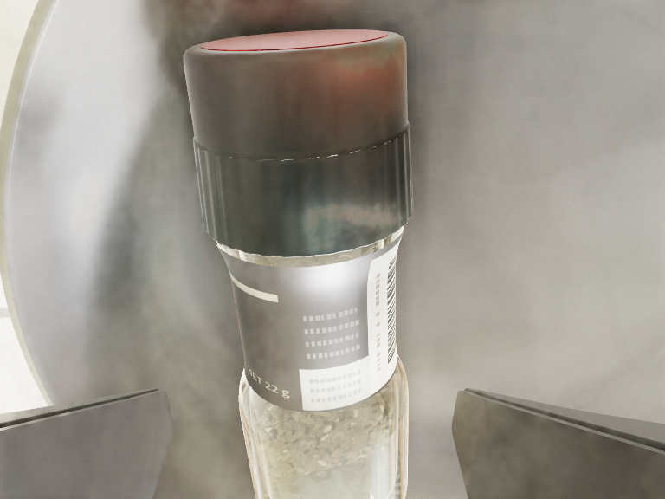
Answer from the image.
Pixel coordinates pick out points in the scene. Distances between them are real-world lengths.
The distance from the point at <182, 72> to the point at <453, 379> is 11.5 centimetres.
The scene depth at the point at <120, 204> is 12.0 centimetres.
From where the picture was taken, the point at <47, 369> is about 11.0 centimetres away.
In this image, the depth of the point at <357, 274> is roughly 9.8 centimetres.
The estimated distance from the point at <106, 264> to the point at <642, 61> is 13.0 centimetres.
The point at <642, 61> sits 11.3 centimetres from the camera.
